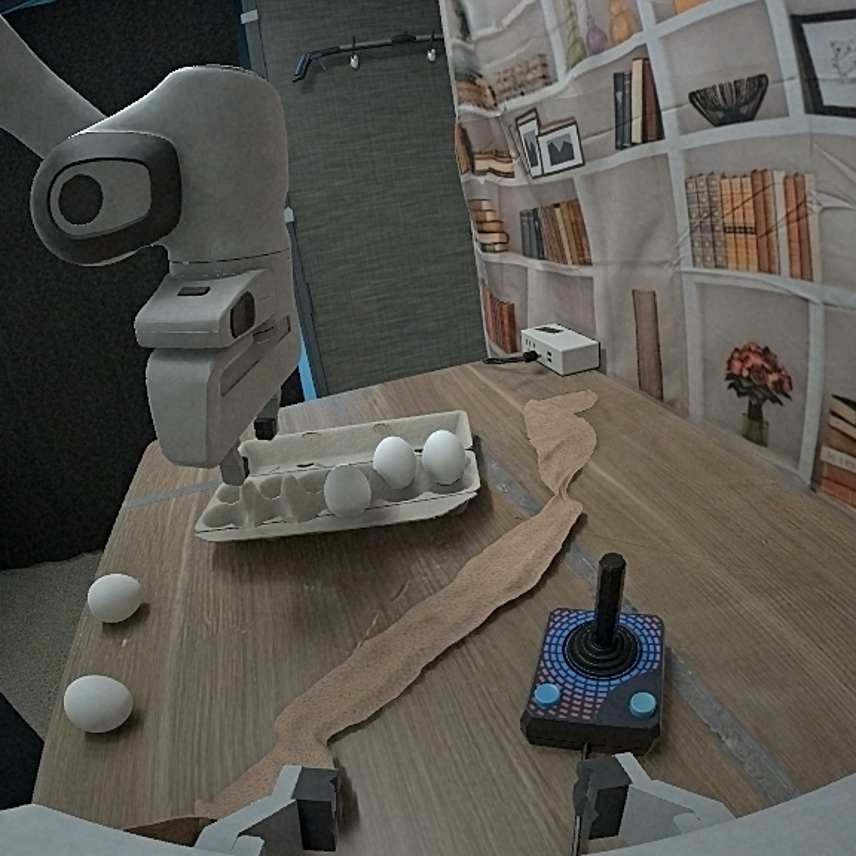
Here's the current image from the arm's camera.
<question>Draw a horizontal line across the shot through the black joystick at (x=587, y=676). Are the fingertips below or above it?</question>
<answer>below</answer>
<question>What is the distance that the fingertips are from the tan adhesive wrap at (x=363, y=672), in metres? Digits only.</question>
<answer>0.250</answer>
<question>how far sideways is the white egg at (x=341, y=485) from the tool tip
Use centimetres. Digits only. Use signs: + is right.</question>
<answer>-7.5</answer>
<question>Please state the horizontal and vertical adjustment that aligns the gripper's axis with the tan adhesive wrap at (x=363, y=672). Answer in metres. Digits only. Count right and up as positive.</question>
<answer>(-0.046, -0.072)</answer>
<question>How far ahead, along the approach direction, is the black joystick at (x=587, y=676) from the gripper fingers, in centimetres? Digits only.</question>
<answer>16.6</answer>
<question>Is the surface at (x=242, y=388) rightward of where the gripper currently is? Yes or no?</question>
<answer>no</answer>
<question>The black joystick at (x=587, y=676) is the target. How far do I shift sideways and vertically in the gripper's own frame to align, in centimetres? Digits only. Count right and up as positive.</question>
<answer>(+9.4, -4.9)</answer>
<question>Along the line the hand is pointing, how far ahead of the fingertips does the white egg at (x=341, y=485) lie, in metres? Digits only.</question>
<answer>0.360</answer>
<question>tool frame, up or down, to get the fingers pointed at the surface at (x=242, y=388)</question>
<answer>up</answer>
